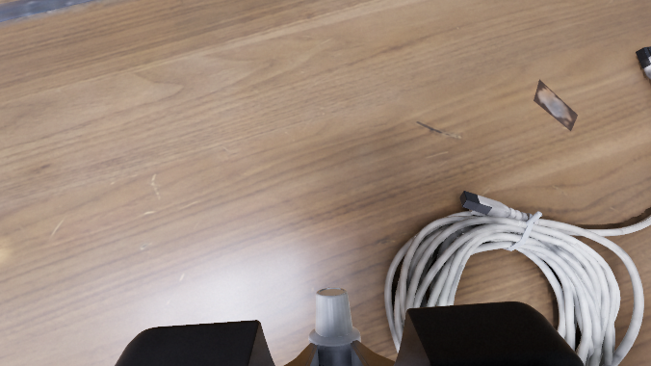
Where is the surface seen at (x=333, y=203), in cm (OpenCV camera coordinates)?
(0.6, 1.6, 24.0)

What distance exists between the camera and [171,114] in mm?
241

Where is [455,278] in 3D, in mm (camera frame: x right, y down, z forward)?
(88, 64, 215)

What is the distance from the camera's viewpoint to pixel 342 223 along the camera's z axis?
238 mm

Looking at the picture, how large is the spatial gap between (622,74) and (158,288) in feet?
1.367

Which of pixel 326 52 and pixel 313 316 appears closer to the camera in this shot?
pixel 313 316

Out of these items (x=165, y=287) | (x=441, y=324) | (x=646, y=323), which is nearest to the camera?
(x=441, y=324)

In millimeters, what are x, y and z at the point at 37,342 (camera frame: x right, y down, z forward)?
(-196, 108, 211)

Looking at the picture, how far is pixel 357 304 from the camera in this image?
0.231m

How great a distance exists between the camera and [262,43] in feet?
0.838

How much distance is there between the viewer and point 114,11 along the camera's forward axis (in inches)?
9.84

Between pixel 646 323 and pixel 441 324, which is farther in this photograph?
pixel 646 323

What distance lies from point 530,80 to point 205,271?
30.4 centimetres

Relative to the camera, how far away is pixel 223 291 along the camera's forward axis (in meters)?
0.225

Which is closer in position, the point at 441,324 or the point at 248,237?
the point at 441,324

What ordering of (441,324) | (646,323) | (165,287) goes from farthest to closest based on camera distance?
(646,323), (165,287), (441,324)

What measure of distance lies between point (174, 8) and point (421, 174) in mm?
245

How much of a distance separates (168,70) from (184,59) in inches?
0.63

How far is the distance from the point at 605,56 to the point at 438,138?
6.80 inches

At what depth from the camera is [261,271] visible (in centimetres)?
22.9

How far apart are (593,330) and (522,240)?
7.5 cm

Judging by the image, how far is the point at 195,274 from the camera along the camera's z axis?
22.5 centimetres

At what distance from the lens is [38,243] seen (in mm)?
220
